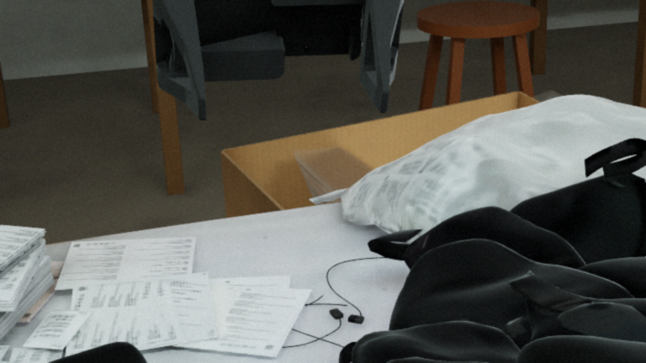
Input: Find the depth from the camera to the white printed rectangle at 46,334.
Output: 67.5 centimetres
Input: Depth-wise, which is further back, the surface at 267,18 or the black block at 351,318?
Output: the black block at 351,318
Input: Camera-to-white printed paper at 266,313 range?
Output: 69.9 centimetres
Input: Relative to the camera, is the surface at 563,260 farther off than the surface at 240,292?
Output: no
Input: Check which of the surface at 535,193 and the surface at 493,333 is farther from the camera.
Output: the surface at 535,193
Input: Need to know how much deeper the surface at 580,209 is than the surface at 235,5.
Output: 10.2 centimetres
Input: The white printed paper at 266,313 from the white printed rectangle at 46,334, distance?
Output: 14.6 centimetres
